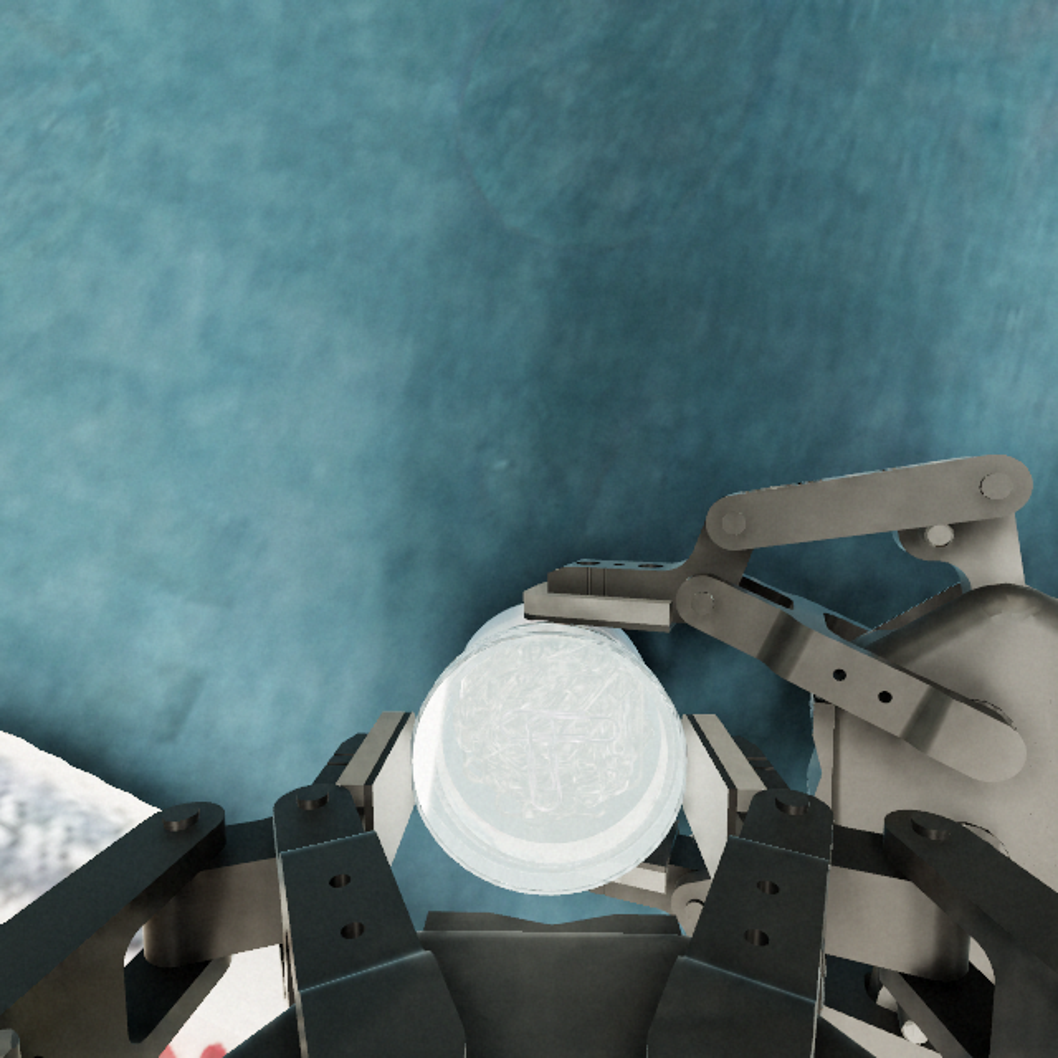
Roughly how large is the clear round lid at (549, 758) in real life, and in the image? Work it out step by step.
True span ~ 6.1 cm
Edges: (409, 758), (686, 758)
Apparent span = 686 - 409 = 277 px
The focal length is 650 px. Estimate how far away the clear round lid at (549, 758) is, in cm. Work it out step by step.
Depth = focal length * true span / apparent span = 650 * 6.1 / 277 = 14.3 cm
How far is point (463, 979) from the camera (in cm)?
6.9
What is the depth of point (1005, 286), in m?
0.176
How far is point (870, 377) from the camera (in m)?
0.179
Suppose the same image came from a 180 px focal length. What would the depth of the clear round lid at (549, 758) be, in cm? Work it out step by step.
Depth = focal length * true span / apparent span = 180 * 6.1 / 277 = 4.0 cm
